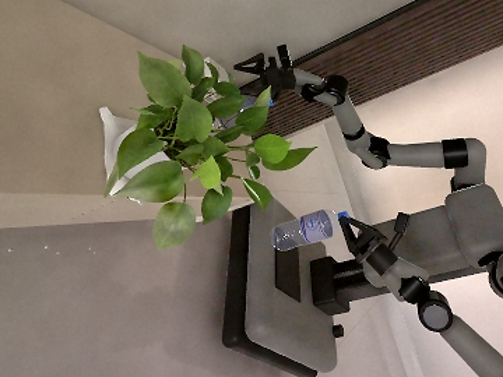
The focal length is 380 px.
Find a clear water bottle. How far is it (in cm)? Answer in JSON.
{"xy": [320, 228], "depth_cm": 85.5}
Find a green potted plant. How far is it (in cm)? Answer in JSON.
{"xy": [144, 150], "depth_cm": 45.4}
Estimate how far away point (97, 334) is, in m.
0.78
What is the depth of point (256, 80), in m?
1.12
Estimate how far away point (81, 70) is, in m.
0.62
